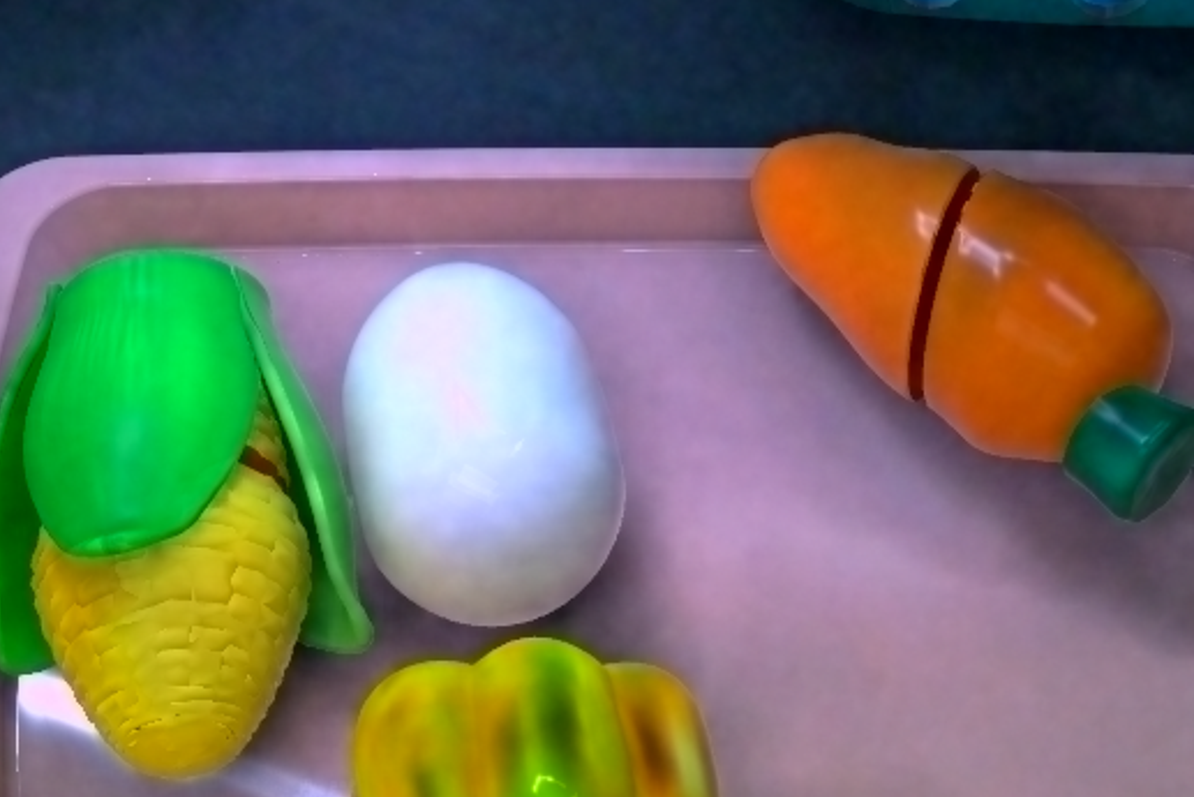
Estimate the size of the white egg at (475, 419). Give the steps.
Real size: about 5.4 cm
Endpoints: (444, 263), (516, 623)
Apparent size = sqrt((516 - 444)^2 + (623 - 263)^2) = 367 px
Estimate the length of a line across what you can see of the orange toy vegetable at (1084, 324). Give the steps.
Real size: about 3.4 cm
Endpoints: (1018, 457), (1122, 248)
Apparent size = sqrt((1122 - 1018)^2 + (457 - 248)^2) = 233 px
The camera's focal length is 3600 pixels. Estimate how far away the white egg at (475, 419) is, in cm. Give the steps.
Distance = focal length * real size / apparent size = 3600 * 5.4 / 367 = 53.0 cm
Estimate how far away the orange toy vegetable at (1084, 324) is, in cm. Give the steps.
Distance = focal length * real size / apparent size = 3600 * 3.4 / 233 = 52.5 cm
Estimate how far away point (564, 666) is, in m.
0.473
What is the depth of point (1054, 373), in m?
0.516
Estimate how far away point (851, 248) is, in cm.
53.3
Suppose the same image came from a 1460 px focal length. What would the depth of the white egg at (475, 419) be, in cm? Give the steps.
Distance = focal length * real size / apparent size = 1460 * 5.4 / 367 = 21.5 cm
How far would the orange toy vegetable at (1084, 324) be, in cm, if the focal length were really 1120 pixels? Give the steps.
Distance = focal length * real size / apparent size = 1120 * 3.4 / 233 = 16.3 cm
